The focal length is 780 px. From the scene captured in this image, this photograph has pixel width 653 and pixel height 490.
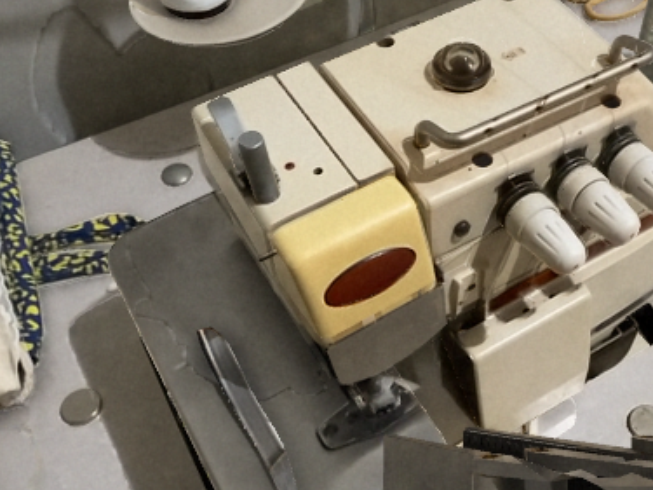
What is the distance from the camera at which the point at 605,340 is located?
49.9 cm

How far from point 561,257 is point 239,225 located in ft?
0.560

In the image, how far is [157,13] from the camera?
55.7 cm

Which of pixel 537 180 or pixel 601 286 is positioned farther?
pixel 601 286

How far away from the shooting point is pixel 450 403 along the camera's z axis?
1.371ft

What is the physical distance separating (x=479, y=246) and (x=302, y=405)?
11.6 centimetres

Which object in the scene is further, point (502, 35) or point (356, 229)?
point (502, 35)

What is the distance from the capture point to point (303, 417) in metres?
0.381

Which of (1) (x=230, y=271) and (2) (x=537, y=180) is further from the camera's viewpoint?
(1) (x=230, y=271)

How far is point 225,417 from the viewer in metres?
0.387

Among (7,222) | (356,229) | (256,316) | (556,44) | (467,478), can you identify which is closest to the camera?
(467,478)

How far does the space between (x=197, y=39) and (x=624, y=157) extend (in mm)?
308

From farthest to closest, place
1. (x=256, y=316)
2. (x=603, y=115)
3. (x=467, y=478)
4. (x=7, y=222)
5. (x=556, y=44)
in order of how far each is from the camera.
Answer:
1. (x=7, y=222)
2. (x=256, y=316)
3. (x=556, y=44)
4. (x=603, y=115)
5. (x=467, y=478)

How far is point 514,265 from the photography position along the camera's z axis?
399mm

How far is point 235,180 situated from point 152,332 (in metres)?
0.124

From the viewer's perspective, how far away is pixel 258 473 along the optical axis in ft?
1.203

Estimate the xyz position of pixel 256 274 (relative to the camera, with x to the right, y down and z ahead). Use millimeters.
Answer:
(-37, 17, 439)

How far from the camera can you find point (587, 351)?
43.1 cm

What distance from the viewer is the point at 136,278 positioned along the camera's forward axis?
44.6 centimetres

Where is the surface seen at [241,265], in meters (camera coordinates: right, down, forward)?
(-0.046, 0.012, 0.443)

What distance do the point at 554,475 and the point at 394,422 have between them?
19.8 centimetres

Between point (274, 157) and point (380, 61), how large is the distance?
7.8 centimetres

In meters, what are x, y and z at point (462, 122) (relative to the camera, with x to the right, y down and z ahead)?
(0.060, -0.054, 0.346)
